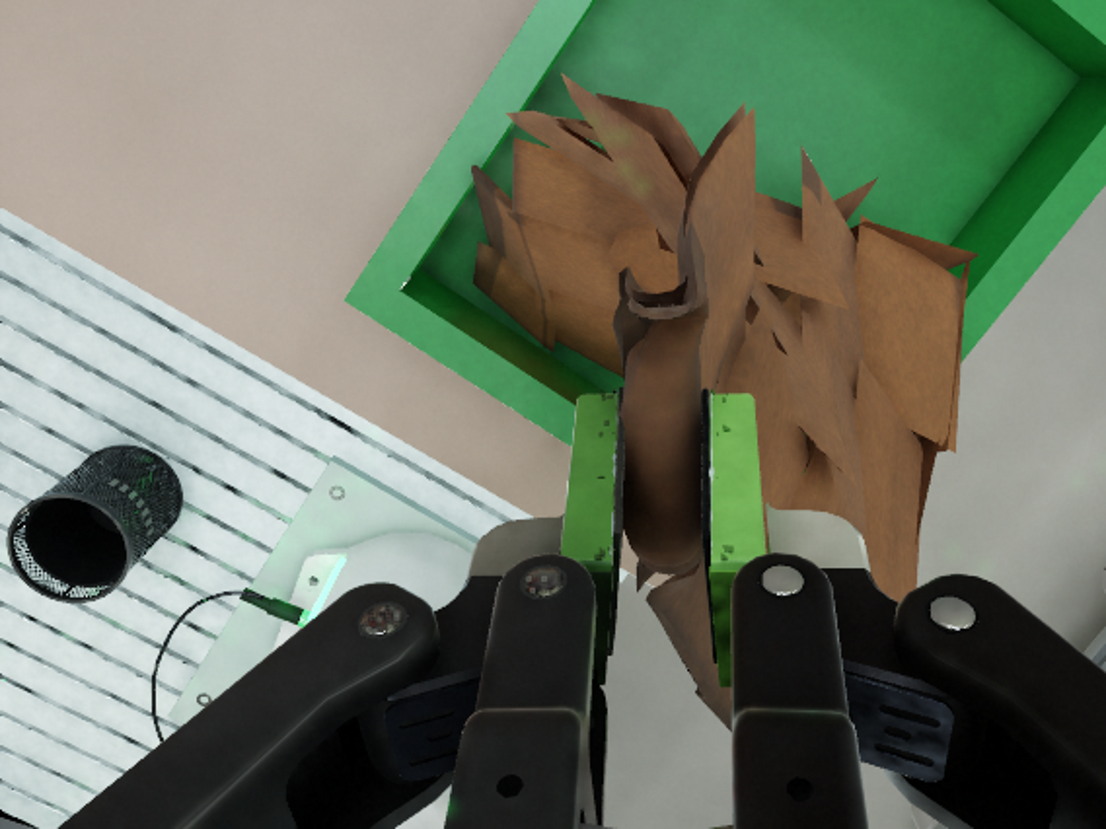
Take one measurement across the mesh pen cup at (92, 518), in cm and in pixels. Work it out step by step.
Actual size ≈ 7.9 cm
Opposite edges: (56, 482), (136, 562)
Size in the image = √((136 − 56)² + (562 − 482)²) = 113 px
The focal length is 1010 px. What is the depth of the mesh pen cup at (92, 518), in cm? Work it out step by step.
Depth = focal length × actual size / size in the image = 1010 × 7.9 / 113 = 70.6 cm
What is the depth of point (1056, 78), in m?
0.598
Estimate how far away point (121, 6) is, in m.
0.568
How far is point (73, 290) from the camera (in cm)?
74.6
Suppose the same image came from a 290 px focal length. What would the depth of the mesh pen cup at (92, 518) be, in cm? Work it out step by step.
Depth = focal length × actual size / size in the image = 290 × 7.9 / 113 = 20.3 cm
